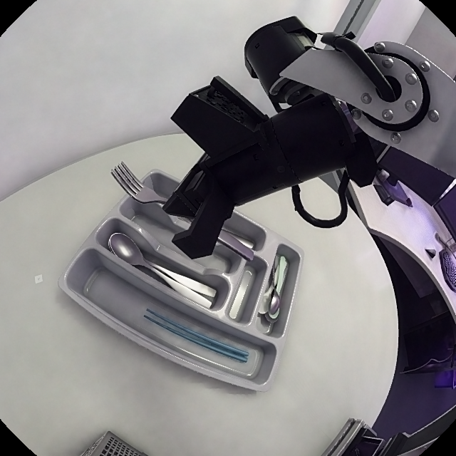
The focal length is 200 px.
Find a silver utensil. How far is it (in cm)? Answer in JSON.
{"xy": [206, 288], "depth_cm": 33.9}
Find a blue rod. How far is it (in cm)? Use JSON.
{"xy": [222, 352], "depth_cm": 28.3}
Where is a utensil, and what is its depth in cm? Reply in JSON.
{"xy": [273, 307], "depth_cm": 32.9}
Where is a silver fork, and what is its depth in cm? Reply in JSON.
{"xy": [150, 196], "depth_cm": 22.7}
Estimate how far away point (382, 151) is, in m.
0.70
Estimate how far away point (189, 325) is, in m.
0.30
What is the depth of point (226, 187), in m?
0.16
